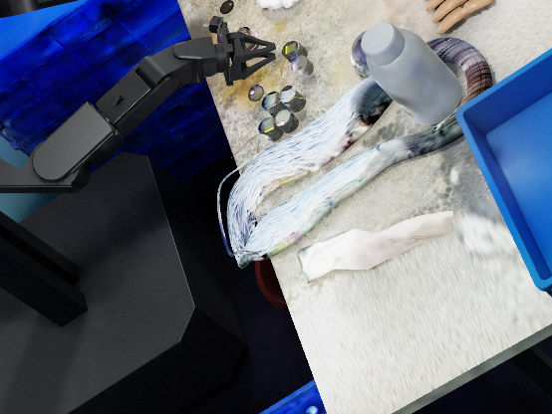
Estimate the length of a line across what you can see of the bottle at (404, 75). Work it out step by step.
Physical size ≈ 11.0 cm
Opposite edges: (387, 93), (431, 49)
Size in pixels = √((431 − 387)² + (93 − 49)²) = 62 px
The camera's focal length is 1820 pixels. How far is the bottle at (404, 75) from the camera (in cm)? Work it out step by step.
Distance = focal length × physical size ÷ size in pixels = 1820 × 11.0 ÷ 62 = 322.9 cm
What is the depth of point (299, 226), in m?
3.353
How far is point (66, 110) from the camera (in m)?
4.330
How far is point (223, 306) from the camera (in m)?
4.218
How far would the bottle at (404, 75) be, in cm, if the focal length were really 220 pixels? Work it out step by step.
Distance = focal length × physical size ÷ size in pixels = 220 × 11.0 ÷ 62 = 39.0 cm
